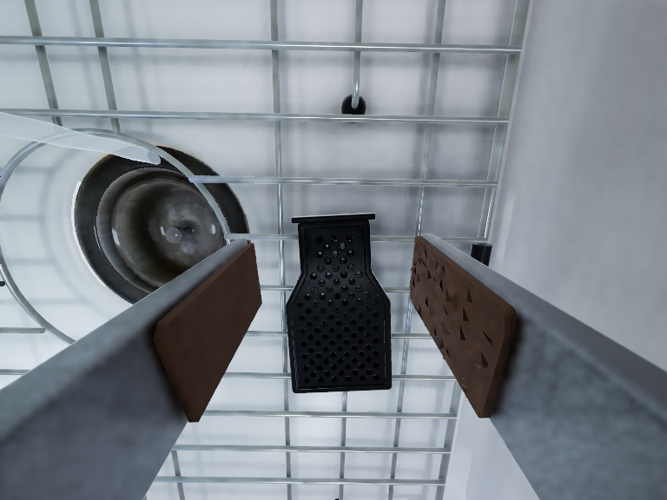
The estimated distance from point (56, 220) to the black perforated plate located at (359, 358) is 19.6 cm.
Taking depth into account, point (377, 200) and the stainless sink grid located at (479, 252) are 5.9 cm apart.
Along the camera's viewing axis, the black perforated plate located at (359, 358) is 12.4 cm out.
